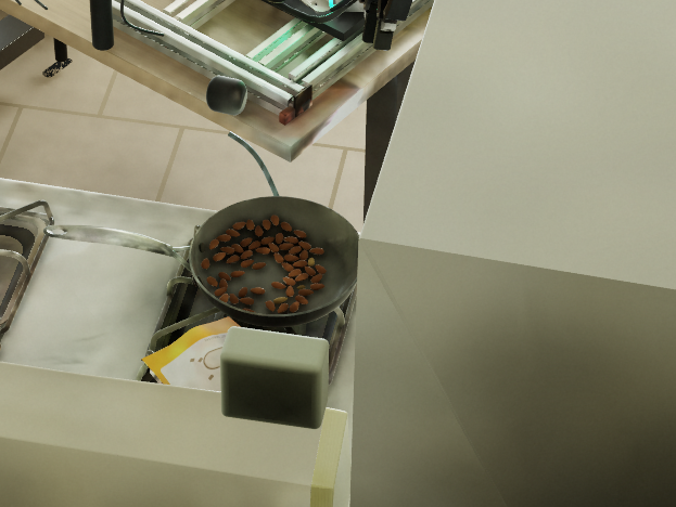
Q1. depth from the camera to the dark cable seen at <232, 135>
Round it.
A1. The dark cable seen at <232, 135> sits about 13 ft away.

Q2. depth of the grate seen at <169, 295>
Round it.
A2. The grate seen at <169, 295> sits about 10 ft away.

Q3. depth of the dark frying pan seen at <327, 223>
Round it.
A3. The dark frying pan seen at <327, 223> sits about 10 ft away.

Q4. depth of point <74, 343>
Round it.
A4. Point <74, 343> sits about 10 ft away.

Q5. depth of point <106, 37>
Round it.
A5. Point <106, 37> sits about 12 ft away.

